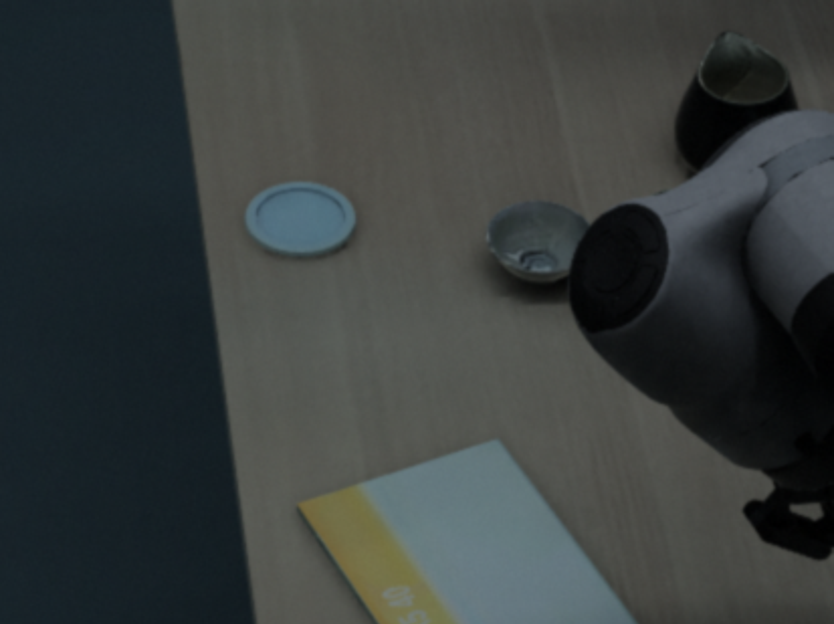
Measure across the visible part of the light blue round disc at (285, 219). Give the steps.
Physical size ≈ 7.8 cm
Edge pixels: (244, 219), (356, 219)
Size in the image = 356 − 244 = 112 px
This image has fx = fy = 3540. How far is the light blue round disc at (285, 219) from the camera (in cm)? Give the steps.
Distance = focal length × physical size ÷ size in the image = 3540 × 7.8 ÷ 112 = 246.5 cm
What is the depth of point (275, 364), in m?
2.347
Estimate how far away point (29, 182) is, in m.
3.844
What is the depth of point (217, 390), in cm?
360.5
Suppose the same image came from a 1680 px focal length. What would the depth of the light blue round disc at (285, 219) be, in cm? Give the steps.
Distance = focal length × physical size ÷ size in the image = 1680 × 7.8 ÷ 112 = 117.0 cm
